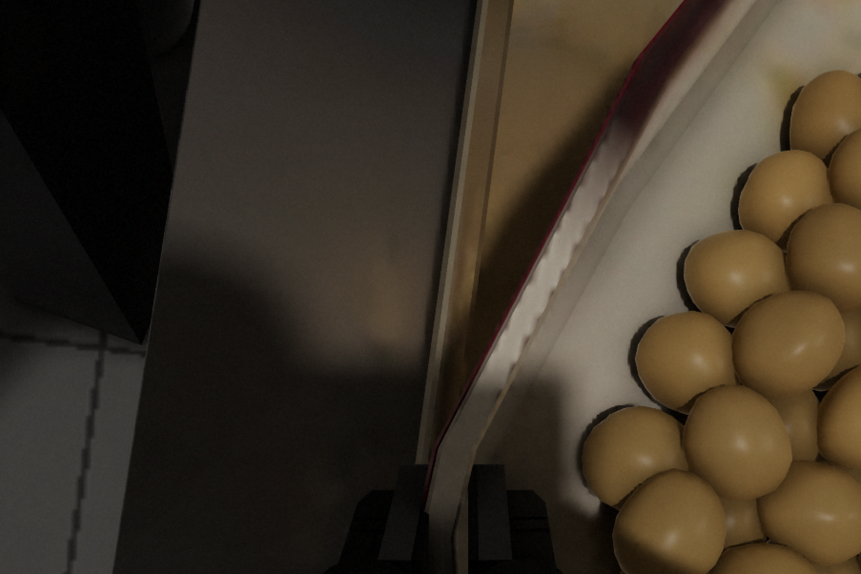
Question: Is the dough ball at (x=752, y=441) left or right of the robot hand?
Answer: right

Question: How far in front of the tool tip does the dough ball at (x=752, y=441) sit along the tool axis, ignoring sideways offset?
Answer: 2.6 cm

